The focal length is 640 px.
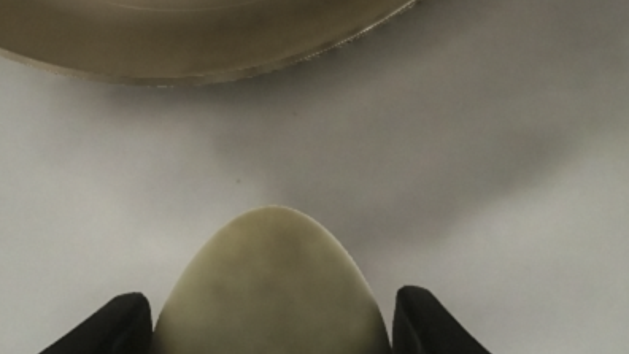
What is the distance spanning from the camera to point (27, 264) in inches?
8.50

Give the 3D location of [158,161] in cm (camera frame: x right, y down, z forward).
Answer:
(-4.7, -0.5, 19.4)

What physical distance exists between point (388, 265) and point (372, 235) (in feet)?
0.037

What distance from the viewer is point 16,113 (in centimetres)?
19.4

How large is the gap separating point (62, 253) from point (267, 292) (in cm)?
13.5

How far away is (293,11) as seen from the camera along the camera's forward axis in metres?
0.160

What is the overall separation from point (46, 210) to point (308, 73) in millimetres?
98

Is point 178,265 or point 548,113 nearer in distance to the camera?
point 548,113

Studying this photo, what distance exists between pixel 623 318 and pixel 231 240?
0.139 m

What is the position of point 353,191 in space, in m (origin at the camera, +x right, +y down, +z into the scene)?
(0.011, 0.004, 0.189)

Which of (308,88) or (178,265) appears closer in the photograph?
(308,88)

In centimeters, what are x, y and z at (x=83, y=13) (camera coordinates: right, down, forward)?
(-6.0, -4.3, 16.9)

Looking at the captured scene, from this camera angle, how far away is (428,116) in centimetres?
17.7

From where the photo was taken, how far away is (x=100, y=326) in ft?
0.348

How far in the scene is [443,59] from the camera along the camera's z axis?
17.1cm

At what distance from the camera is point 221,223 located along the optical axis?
0.653 ft

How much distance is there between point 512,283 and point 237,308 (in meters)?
0.117

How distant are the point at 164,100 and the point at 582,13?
4.48 inches

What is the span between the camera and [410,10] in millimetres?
167

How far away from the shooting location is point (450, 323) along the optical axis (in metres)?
0.107
